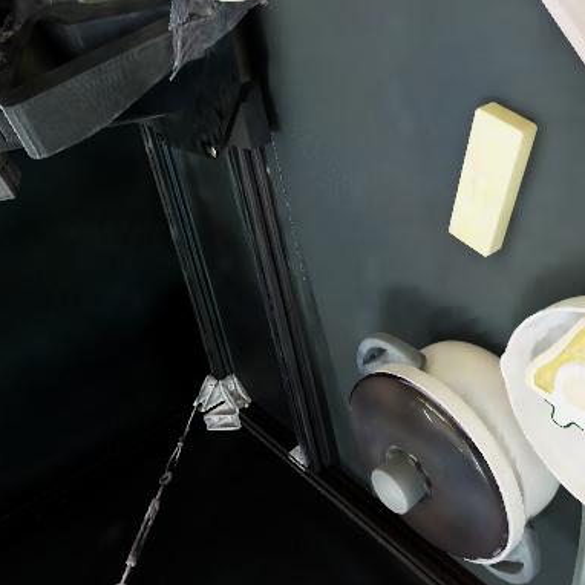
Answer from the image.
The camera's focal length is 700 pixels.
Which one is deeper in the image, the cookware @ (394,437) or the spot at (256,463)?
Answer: spot at (256,463)
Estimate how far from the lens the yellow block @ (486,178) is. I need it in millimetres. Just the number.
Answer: 332
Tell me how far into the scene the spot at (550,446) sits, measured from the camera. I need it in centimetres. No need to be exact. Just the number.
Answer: 36
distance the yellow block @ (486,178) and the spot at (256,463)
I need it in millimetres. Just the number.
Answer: 471
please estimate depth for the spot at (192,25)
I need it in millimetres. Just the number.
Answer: 187
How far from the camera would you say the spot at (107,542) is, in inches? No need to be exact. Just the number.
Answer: 27
